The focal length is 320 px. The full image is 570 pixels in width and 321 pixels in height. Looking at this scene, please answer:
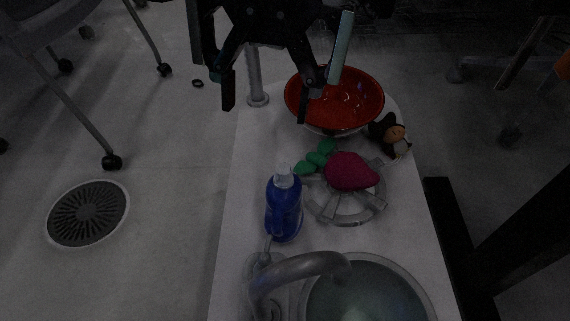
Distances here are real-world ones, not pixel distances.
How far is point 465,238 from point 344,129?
0.56m

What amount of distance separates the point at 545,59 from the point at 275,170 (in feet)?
4.11

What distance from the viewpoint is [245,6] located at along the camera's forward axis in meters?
0.25

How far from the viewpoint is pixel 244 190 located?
49.3cm

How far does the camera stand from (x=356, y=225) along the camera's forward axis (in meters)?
0.45

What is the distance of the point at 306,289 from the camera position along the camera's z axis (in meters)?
0.40

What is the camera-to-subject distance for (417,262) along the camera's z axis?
1.375 ft

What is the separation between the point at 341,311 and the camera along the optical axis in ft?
1.44

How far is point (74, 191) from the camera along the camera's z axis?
3.325 ft

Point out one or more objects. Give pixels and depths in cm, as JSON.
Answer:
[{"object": "blue bottle", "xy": [282, 211], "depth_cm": 37.3}, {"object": "toy tap spout", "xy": [279, 276], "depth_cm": 25.3}, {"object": "pink plush beet", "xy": [340, 165], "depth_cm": 44.2}]

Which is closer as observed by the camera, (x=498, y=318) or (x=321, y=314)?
(x=321, y=314)

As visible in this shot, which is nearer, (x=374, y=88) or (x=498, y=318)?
(x=374, y=88)

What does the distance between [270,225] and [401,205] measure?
20.0cm

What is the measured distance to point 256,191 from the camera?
0.49 meters

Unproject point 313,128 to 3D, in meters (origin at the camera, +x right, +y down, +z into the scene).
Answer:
(0.043, -0.048, 0.482)

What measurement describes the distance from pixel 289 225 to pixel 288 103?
19.3cm

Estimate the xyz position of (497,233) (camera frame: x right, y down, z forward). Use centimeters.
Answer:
(41.1, 14.2, 62.3)

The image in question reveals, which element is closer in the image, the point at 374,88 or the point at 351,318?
the point at 351,318
